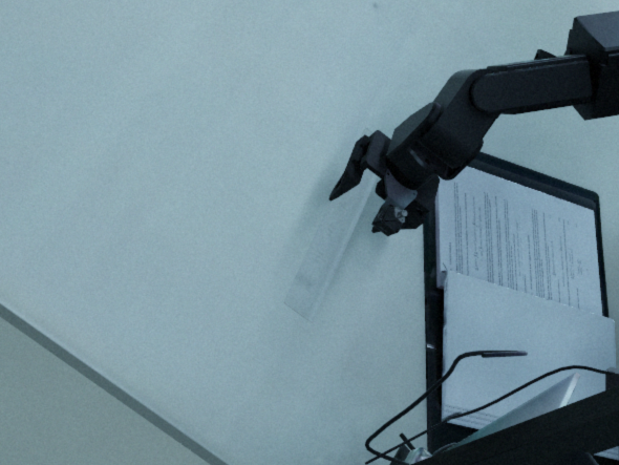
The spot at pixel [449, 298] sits 1.63 meters from the camera.
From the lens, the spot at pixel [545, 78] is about 1.45 meters away.
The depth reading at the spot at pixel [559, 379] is 1.69 meters.
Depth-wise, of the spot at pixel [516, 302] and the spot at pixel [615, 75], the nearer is the spot at pixel [615, 75].
